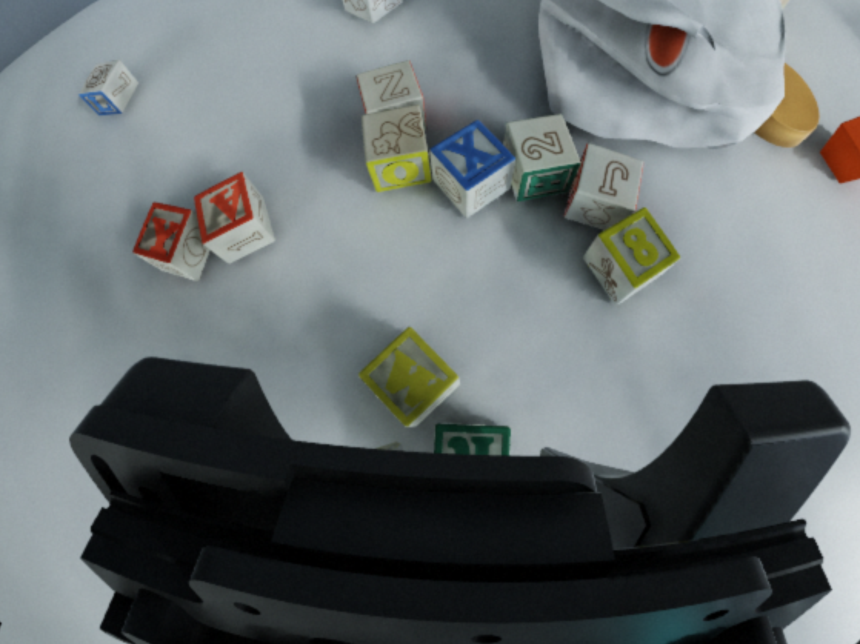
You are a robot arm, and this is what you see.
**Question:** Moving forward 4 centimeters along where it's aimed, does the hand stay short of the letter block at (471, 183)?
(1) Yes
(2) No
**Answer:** 1

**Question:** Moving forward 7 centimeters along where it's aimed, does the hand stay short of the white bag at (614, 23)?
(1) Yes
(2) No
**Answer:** 1

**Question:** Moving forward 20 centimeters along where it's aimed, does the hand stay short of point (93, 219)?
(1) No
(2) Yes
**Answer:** 1

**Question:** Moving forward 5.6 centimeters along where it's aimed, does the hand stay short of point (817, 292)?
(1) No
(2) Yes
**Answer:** 2

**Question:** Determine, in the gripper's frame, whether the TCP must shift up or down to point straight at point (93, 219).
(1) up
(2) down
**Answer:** 1

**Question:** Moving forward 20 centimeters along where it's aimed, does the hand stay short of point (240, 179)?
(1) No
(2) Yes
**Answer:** 1

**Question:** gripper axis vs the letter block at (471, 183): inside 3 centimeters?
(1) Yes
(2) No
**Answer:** 2

